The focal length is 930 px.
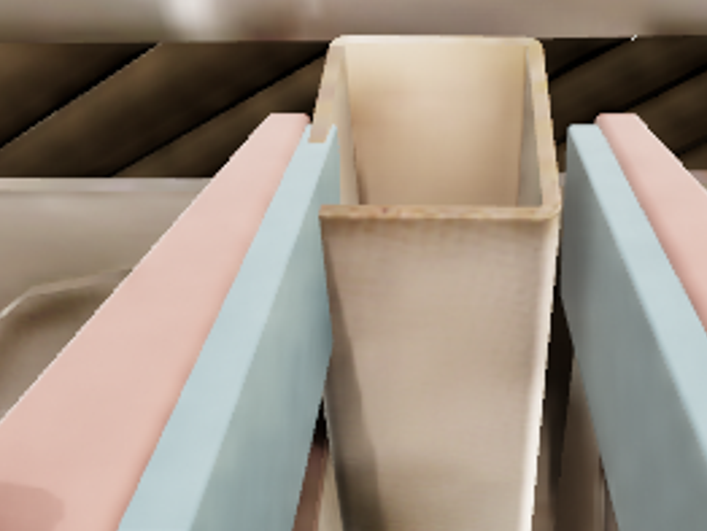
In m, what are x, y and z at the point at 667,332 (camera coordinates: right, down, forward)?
(0.019, 0.004, 0.054)

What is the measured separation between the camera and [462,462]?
0.345ft

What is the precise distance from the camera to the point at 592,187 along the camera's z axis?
0.08 metres

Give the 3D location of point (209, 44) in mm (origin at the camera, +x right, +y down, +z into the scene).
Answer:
(-30, -46, 191)

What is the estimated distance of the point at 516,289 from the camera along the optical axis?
85 millimetres

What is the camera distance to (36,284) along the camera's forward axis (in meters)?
0.15

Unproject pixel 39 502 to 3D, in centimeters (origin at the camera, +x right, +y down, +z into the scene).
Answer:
(-1.3, 1.0, 4.3)

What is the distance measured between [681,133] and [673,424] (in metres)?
0.15

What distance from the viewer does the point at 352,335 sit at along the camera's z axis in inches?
3.61

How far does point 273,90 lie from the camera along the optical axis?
19.9cm

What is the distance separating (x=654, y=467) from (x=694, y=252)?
1.5 centimetres

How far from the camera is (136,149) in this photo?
21.6 centimetres

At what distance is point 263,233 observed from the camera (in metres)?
0.07

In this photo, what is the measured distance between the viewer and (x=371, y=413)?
10.0 centimetres
